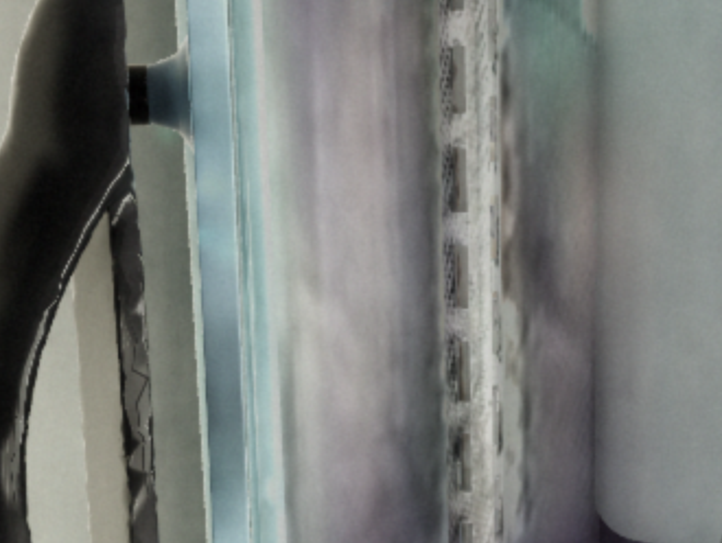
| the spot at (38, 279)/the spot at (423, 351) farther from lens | The spot at (423, 351). |
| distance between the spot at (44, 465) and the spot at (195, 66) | 7.5 inches. |
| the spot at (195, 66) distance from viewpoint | 7.1 inches. |
